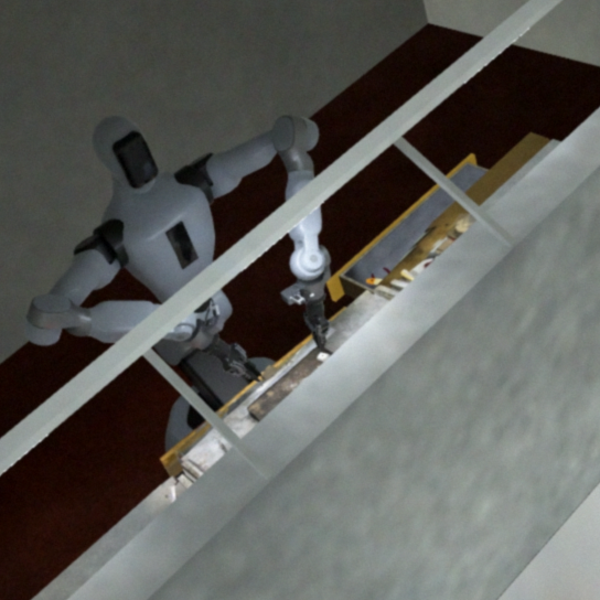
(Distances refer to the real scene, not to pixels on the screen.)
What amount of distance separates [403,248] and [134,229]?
1.109 m

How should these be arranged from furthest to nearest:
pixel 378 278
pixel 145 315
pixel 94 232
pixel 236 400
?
pixel 378 278
pixel 236 400
pixel 94 232
pixel 145 315

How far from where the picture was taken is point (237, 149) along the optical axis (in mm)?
3124

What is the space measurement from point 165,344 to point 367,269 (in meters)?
0.728

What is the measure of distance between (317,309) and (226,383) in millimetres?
750

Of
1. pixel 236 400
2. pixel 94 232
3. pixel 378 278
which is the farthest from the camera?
pixel 378 278

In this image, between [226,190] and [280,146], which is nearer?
[280,146]

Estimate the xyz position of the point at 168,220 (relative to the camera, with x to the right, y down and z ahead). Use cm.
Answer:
(-36.8, -22.3, 309.4)

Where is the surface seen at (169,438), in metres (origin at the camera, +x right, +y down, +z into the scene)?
(-0.451, 0.478, 3.828)

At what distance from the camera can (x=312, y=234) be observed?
2.956m

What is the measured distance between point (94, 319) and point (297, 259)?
1.817ft

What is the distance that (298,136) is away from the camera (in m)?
2.969

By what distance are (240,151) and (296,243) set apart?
12.64 inches

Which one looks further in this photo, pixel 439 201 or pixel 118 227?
pixel 439 201

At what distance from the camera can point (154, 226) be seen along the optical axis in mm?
3081

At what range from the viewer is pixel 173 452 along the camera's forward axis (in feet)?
10.918

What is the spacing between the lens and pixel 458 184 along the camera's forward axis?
155.40 inches

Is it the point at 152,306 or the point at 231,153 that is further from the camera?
the point at 231,153

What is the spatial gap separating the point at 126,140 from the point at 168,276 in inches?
16.96

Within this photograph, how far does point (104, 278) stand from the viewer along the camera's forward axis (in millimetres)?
3039

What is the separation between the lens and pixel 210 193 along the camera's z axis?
318.9 centimetres

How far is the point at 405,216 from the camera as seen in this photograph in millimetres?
3829

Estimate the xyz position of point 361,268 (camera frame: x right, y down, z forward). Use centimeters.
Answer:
(20.7, -10.6, 374.6)
